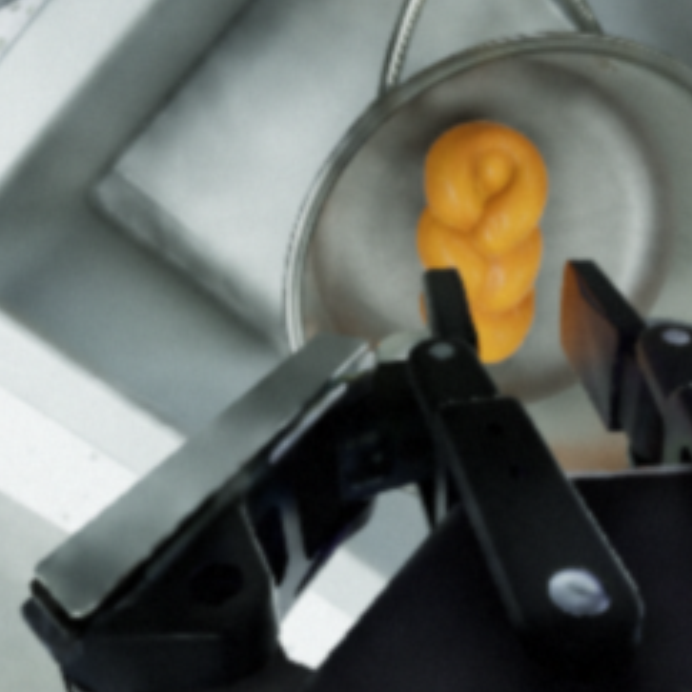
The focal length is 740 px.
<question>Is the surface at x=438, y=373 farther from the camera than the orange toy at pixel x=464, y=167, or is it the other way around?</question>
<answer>orange toy at pixel x=464, y=167</answer>
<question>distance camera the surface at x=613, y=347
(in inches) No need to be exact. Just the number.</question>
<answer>5</answer>
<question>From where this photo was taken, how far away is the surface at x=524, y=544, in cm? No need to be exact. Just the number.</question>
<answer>8</answer>
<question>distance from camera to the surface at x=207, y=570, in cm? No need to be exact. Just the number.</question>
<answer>8</answer>
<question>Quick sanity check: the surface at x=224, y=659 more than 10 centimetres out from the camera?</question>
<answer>no</answer>
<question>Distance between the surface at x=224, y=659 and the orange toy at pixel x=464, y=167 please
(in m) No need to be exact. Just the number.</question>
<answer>0.16</answer>
